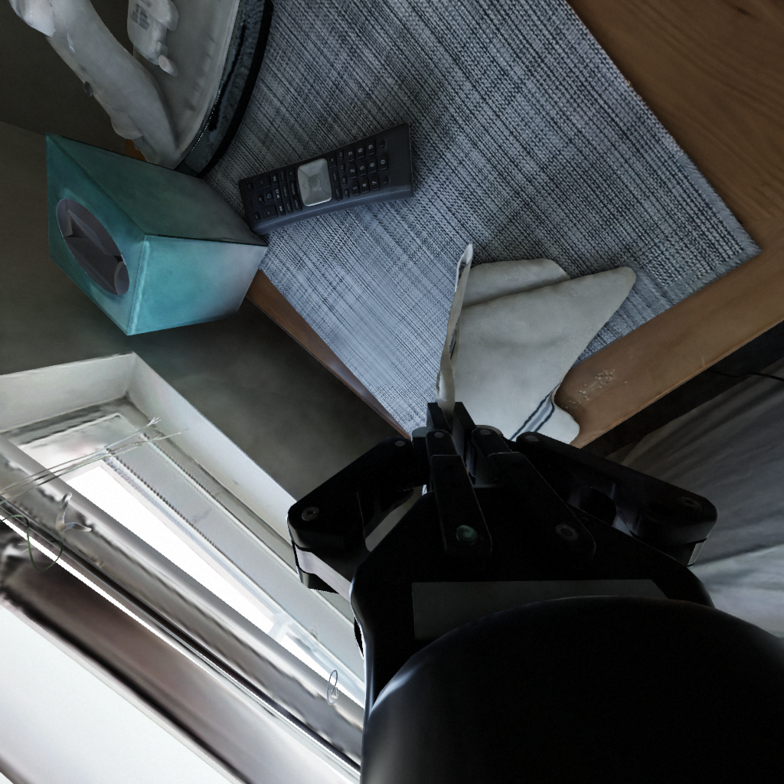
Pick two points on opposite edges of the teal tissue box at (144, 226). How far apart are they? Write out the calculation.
Real size ~ 16.5 cm
Opposite edges: (116, 323), (163, 166)
Size in pixels = sqrt((163 - 116)**2 + (323 - 166)**2) = 164 px
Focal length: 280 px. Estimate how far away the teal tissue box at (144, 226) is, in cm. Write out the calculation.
Depth = focal length * real size / size in pixels = 280 * 16.5 / 164 = 28.2 cm
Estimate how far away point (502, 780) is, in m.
0.027
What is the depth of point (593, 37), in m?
0.193
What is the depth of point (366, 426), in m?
0.461
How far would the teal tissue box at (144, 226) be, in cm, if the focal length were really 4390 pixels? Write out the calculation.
Depth = focal length * real size / size in pixels = 4390 * 16.5 / 164 = 441.7 cm
